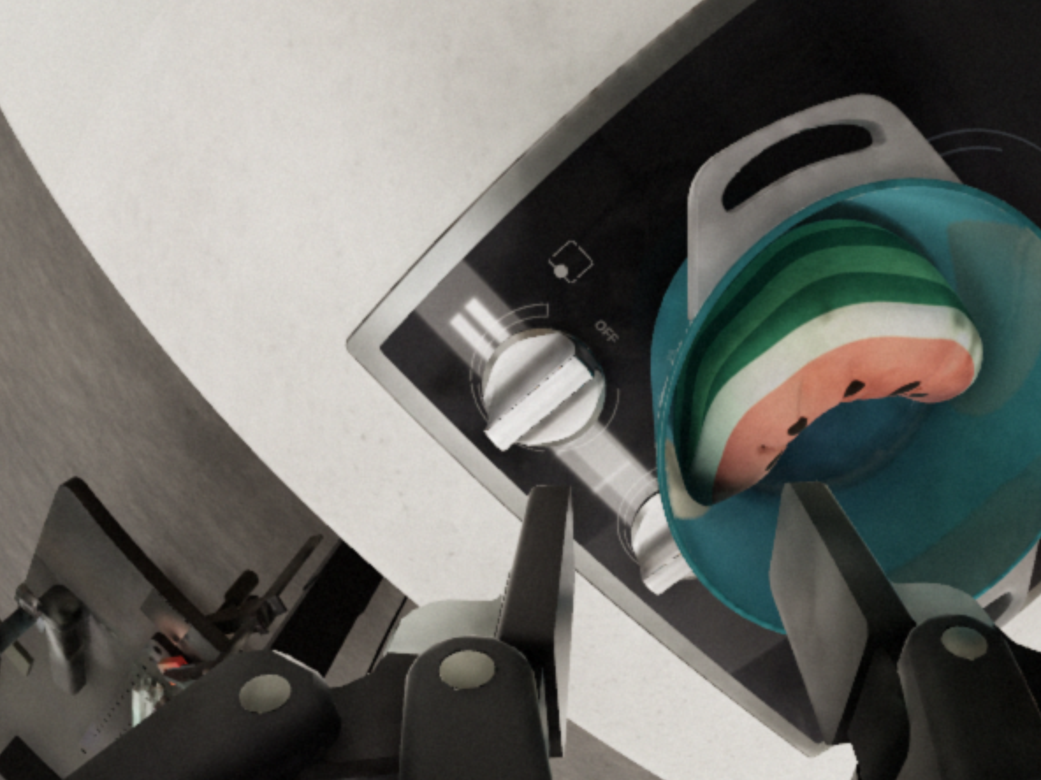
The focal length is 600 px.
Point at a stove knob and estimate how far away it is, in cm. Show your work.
Location: (517, 390)
Edges: (482, 390), (604, 385)
Apparent size = √((604 - 482)² + (390 - 385)²) = 122 px
Real size ≈ 4.1 cm
Distance = focal length · real size / apparent size = 600 · 4.1 / 122 = 20.2 cm
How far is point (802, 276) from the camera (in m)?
0.143
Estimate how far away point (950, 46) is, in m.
0.161
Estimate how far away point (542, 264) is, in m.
0.188
